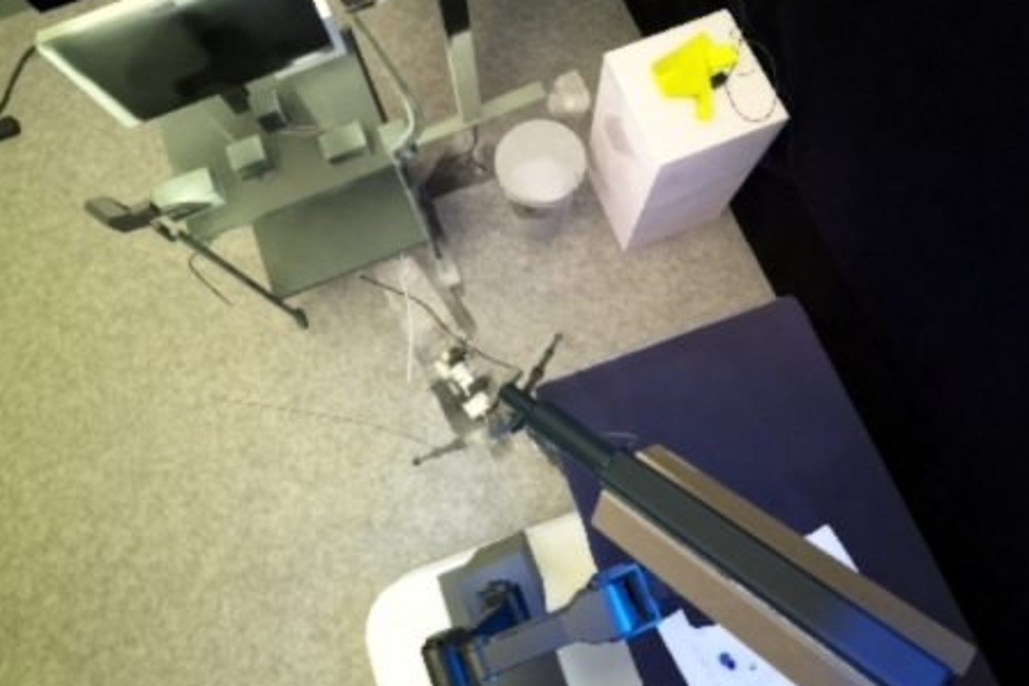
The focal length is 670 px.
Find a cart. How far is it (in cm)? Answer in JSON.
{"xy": [252, 155], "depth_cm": 157.3}
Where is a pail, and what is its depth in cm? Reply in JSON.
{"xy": [526, 155], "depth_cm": 202.1}
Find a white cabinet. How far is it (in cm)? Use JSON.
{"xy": [657, 183], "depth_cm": 182.0}
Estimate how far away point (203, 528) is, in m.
2.212
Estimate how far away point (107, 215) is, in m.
1.434
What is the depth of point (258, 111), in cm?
158.9
